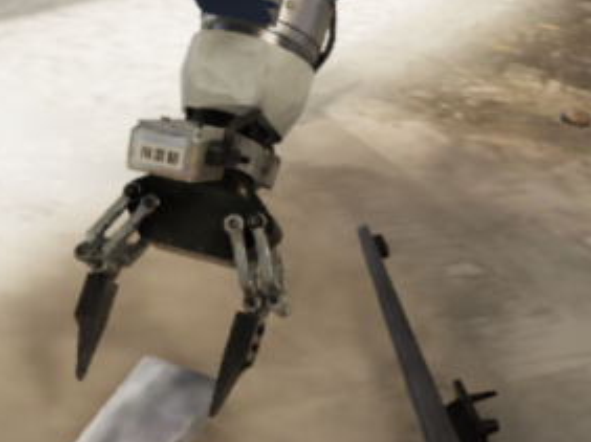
**How far away from the viewer does the tapered grey metal slab at (162,422) sit? Tell me briefly.**
Roughly 79.4 centimetres.

**What's the depth of the spot at (296,28) in this frame? Tell me briefly.**
The camera is 80.2 centimetres from the spot at (296,28).

**I'd like the distance from the camera to the spot at (233,357). Tell me briefly.**
It's 77.2 centimetres away.

**How far is the spot at (424,373) from me, looking through this camera? Tell me briefly.**
It's roughly 84.2 centimetres from the lens.

**Work out how far the spot at (95,426) is from the camera's viewpoint. Tell me briefly.**
The spot at (95,426) sits about 78.4 centimetres away.

**How far is the spot at (235,49) from where the picture was taken? Tell me briefly.**
It's about 78.8 centimetres away.

**What is the depth value of the spot at (204,420)? Tell me briefly.**
Roughly 81.2 centimetres from the viewpoint.

**Depth estimate for the spot at (416,380), please. Tell me briefly.**
Somewhere near 83.8 centimetres.

